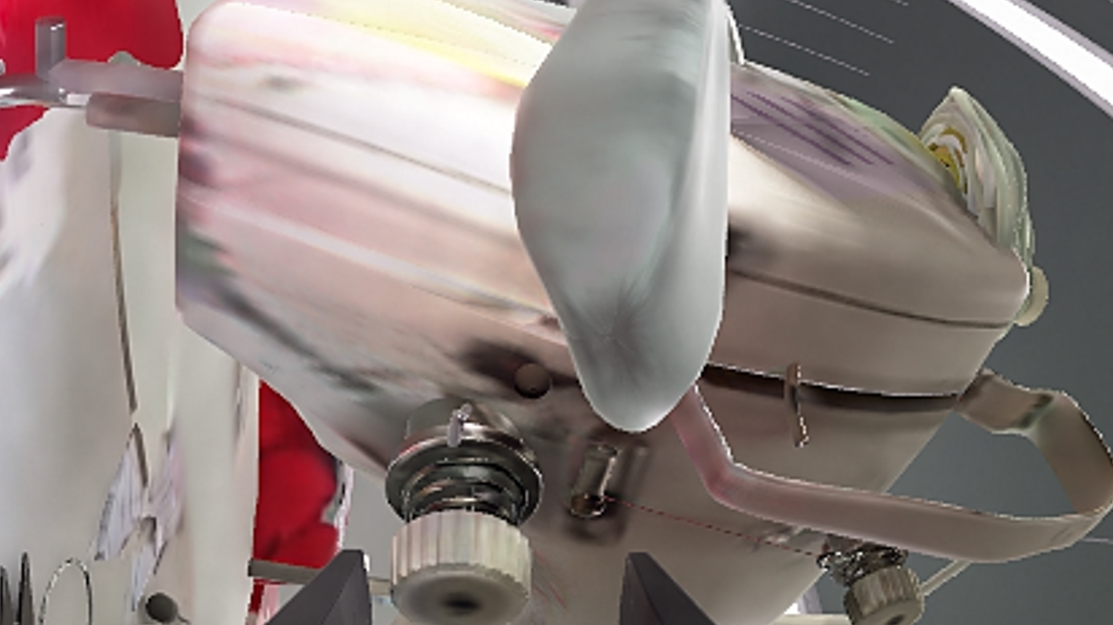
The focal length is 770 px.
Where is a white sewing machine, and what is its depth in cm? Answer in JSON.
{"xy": [583, 300], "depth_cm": 4.8}
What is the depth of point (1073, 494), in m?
0.14
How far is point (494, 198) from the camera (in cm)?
10.6
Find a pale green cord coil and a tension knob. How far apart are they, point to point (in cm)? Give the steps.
Pale green cord coil: at (982, 162), depth: about 12.5 cm
Tension knob: at (435, 569), depth: about 10.3 cm
Offset across the image: about 12.0 cm
Depth offset = 12.5 - 10.3 = 2.2 cm
Distance = sqrt(offset across the image^2 + depth offset^2) = sqrt(12.0^2 + 2.2^2) = 12.2 cm
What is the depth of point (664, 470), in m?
0.13
